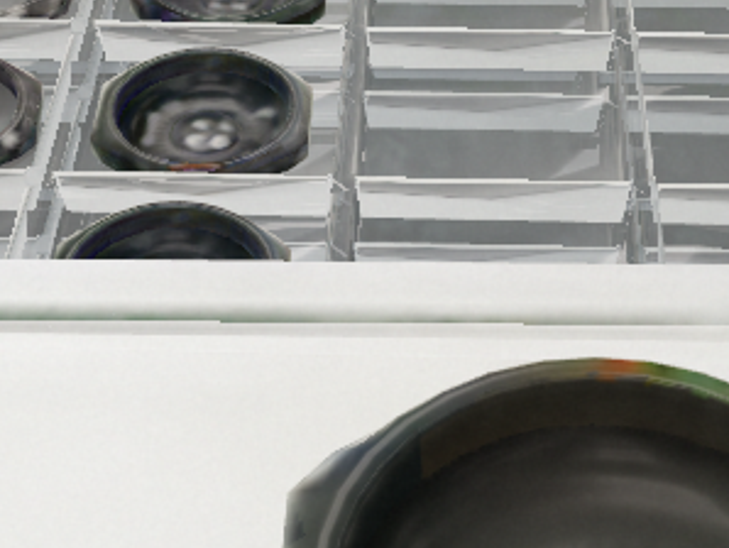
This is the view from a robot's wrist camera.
the spot at 59,358 depth value: 275mm
the spot at 419,544 depth value: 137mm
the spot at 671,524 depth value: 139mm
the spot at 204,223 depth value: 372mm
the spot at 311,348 depth value: 281mm
the spot at 598,541 depth value: 138mm
